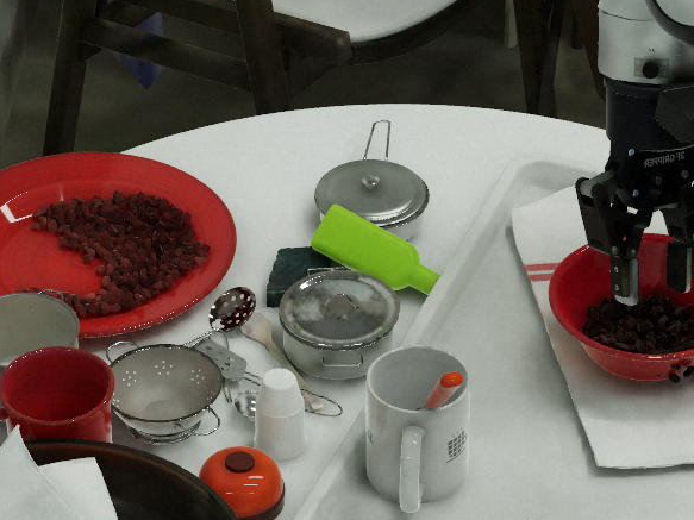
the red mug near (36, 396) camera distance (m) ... 2.29
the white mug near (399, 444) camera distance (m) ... 2.20
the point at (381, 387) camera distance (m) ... 2.25
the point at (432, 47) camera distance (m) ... 4.05
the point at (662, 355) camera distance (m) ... 2.29
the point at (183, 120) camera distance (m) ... 3.92
